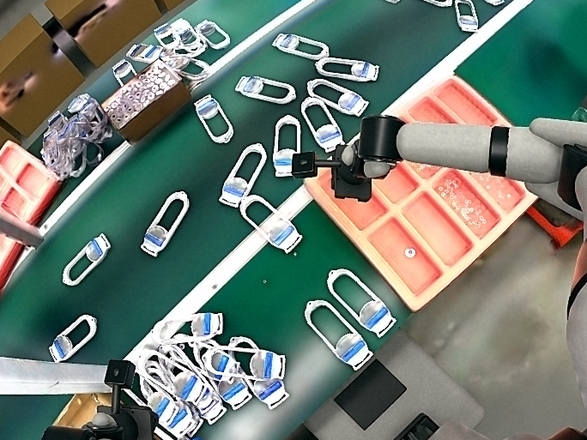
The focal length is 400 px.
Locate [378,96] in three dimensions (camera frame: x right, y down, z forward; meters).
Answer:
(0.194, -0.288, 0.872)

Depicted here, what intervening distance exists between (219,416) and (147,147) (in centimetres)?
64.1

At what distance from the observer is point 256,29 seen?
3.321 ft

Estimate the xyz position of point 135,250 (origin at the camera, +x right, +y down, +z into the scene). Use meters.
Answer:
(-0.351, 0.063, 0.827)

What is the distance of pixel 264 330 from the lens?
72.4 centimetres

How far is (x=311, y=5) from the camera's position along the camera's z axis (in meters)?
1.02

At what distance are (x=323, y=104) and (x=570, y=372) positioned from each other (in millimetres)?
1425

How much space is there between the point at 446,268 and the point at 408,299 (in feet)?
0.30

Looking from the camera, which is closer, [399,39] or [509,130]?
[509,130]

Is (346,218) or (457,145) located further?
(346,218)

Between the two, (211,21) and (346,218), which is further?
(211,21)

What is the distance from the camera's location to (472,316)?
140.5 cm

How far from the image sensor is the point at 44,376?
0.49 metres

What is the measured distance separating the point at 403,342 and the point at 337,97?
0.82 meters

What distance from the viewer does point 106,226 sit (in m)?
0.86

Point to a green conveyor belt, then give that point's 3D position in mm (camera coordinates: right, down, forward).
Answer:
[155, 169], at (-325, -122, 893)

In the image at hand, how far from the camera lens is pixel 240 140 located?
2.894 ft

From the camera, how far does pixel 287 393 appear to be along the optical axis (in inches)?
26.29

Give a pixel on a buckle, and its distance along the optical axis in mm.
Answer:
(264, 364), 678 mm
